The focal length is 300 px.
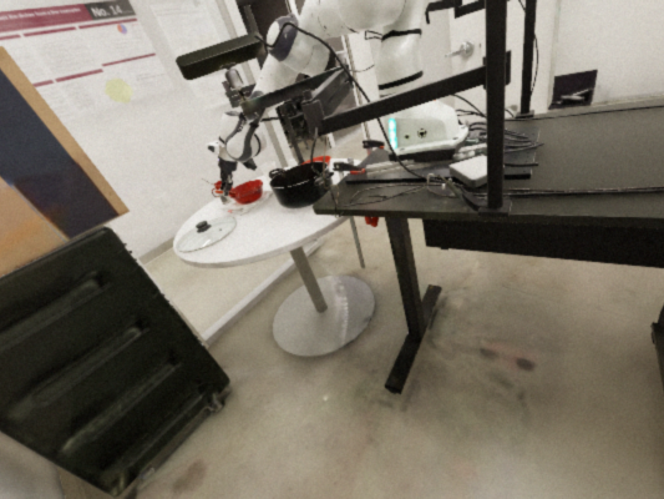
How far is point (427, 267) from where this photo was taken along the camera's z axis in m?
1.76

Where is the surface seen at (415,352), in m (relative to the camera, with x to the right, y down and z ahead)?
(0.360, 0.439, 1.251)

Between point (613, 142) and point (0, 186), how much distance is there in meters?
1.50

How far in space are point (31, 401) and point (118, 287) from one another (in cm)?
37.6

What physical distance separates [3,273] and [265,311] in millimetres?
1179

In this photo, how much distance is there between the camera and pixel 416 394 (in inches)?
46.18

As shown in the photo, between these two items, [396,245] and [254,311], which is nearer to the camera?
[396,245]

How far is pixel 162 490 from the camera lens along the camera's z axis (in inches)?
46.73

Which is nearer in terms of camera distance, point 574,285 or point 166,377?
point 166,377

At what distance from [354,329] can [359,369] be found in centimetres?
22.0

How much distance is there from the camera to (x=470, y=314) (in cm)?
139.7

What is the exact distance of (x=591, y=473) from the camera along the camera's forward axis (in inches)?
32.67

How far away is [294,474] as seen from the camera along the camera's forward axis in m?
1.08

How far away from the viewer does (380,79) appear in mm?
729

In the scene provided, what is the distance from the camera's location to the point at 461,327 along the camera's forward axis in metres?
1.36

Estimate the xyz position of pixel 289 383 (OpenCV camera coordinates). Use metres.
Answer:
(-0.192, 0.626, 1.402)

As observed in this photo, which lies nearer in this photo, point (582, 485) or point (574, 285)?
point (582, 485)
